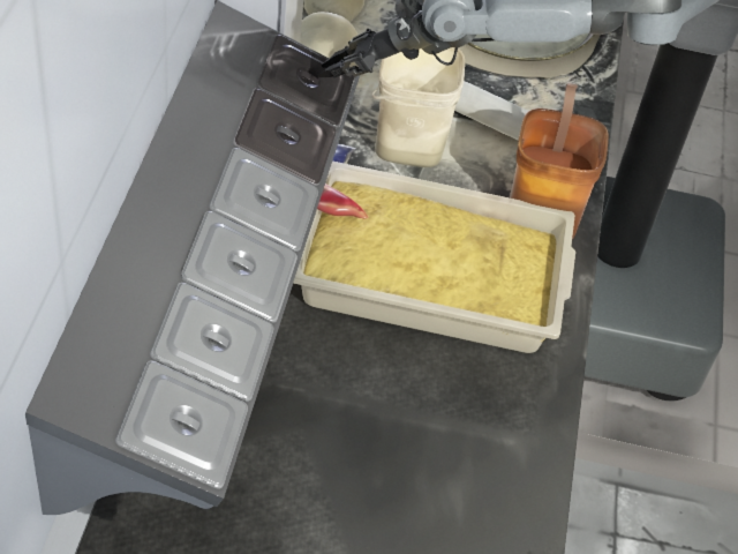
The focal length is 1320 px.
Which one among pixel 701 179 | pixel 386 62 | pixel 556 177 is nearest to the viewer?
pixel 556 177

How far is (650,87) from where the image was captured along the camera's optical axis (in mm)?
3046

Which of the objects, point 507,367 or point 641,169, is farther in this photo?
point 641,169

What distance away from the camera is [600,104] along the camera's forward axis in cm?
301.6

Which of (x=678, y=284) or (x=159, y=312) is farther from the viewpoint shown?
(x=678, y=284)

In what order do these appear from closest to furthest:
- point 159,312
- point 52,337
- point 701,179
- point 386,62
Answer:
point 52,337, point 159,312, point 386,62, point 701,179

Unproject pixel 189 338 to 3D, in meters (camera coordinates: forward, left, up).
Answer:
(2.062, 0.280, -0.096)

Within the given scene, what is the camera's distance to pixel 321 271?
2481 millimetres

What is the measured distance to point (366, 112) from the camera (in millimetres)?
2917

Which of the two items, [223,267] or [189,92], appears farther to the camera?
[189,92]

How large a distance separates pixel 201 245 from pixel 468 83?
0.964m

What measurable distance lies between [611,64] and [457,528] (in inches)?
52.76

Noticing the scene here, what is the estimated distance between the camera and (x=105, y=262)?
2085mm

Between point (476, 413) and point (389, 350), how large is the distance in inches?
8.20

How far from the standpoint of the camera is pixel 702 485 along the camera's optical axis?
136.93 inches

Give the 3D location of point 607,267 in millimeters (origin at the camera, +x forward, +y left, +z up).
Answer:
(3441, -620, 26)

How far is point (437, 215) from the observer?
2623 mm

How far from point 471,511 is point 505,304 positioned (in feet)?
1.416

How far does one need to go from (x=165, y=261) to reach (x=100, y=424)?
328mm

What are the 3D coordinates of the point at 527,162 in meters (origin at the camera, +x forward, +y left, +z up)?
(2.562, -0.307, 0.222)

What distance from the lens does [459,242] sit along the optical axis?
8.485ft

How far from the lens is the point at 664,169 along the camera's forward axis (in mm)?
3181

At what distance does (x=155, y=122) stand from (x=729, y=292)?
2.089m
